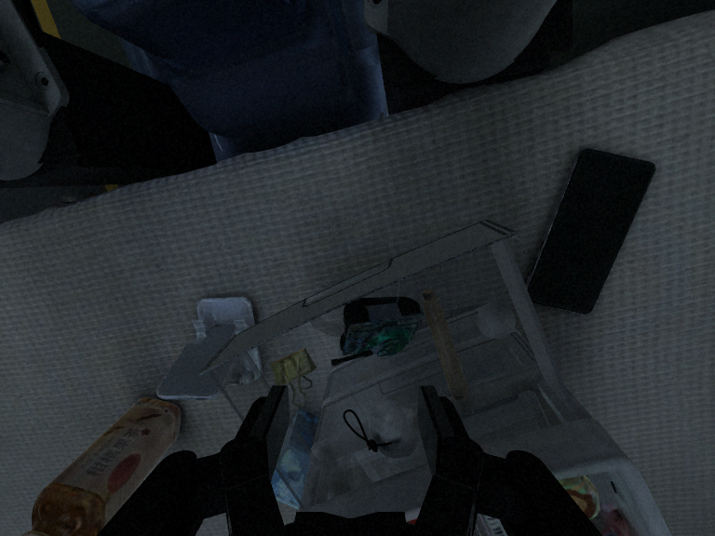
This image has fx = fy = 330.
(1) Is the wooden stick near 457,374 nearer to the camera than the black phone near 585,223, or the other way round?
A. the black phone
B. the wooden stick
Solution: B
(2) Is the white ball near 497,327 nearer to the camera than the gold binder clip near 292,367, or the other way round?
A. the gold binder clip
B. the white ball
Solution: B
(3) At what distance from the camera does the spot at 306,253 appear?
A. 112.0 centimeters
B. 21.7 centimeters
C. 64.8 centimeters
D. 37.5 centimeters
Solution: D
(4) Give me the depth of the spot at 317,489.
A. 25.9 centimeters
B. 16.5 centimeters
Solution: A
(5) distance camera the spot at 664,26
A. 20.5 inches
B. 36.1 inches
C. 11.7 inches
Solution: C
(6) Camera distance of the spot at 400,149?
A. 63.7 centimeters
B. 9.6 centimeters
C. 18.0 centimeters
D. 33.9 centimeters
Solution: D
